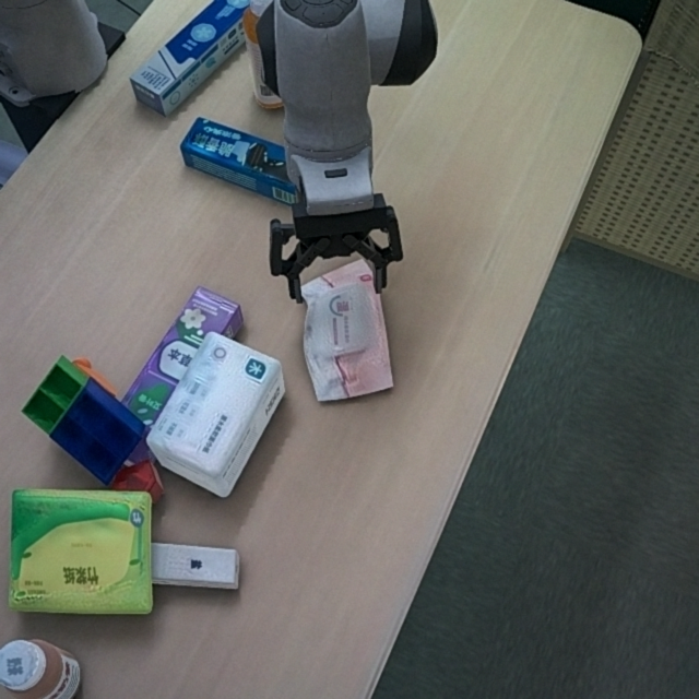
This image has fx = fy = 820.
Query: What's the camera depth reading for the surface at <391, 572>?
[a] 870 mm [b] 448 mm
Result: [a] 870 mm
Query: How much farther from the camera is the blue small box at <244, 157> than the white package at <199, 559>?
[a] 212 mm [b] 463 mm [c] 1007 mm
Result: [a] 212 mm
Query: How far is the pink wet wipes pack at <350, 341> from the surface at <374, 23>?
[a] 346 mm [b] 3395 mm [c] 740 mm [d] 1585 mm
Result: [a] 346 mm
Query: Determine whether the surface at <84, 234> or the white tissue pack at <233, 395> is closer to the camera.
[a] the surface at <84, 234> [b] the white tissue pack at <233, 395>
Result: [b] the white tissue pack at <233, 395>
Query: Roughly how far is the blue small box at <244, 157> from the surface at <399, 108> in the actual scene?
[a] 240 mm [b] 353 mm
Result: [a] 240 mm
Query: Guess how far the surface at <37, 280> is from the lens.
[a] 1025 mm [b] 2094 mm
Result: [a] 1025 mm
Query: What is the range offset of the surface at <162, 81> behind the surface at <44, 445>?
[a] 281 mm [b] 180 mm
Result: [b] 180 mm
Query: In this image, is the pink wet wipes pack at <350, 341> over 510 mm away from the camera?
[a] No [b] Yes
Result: [b] Yes
